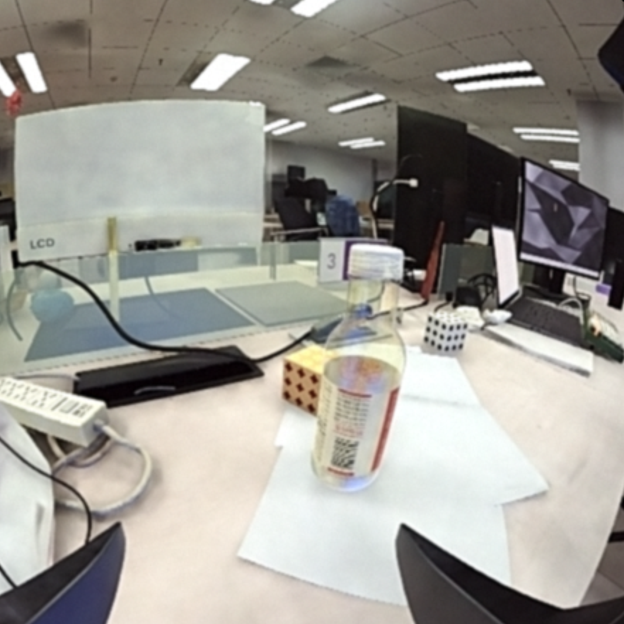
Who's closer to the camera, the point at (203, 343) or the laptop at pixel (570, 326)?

The point at (203, 343).

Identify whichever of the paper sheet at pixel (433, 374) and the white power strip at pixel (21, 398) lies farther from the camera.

The paper sheet.

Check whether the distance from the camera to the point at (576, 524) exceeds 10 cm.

Yes.

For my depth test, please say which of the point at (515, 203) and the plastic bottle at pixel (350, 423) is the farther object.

The point at (515, 203).

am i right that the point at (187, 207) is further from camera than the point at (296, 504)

Yes.

